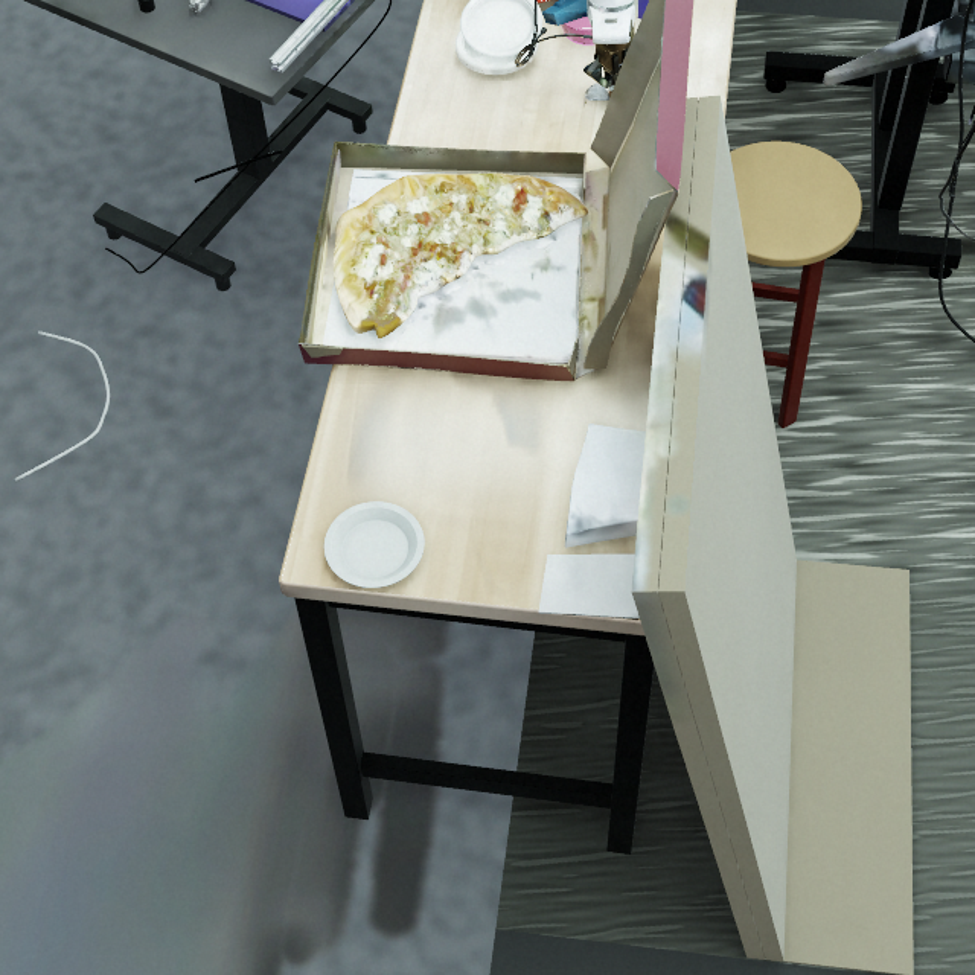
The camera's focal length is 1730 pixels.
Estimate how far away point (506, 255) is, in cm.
296.4
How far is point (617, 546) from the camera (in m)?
2.643
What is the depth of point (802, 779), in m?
3.421
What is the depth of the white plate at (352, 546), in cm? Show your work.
Actual span ≈ 15.3 cm
Opposite edges: (324, 544), (425, 544)
Span in pixels = 425 - 324 = 101 px
Depth = focal length · actual span / span in pixels = 1730 · 15.3 / 101 = 262.1 cm
